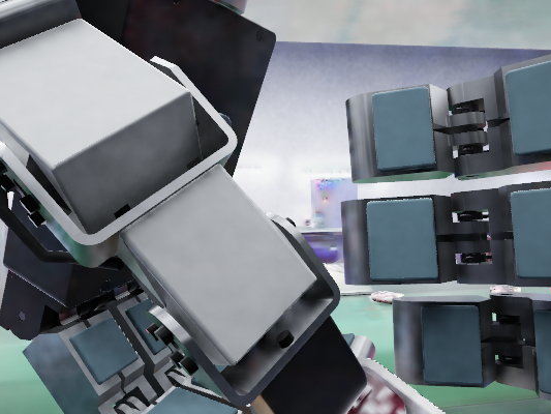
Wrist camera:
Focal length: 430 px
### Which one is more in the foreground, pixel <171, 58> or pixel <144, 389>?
Looks like pixel <171, 58>.

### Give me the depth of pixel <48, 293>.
That's 16.4 cm.

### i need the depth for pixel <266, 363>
9.4 cm, roughly.

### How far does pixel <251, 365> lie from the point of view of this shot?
I'd estimate 9.7 cm.

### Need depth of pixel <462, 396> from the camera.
It's roughly 40.1 cm from the lens.

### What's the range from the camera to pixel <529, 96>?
I'd estimate 10.4 cm.

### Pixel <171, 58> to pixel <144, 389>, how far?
approx 13.9 cm

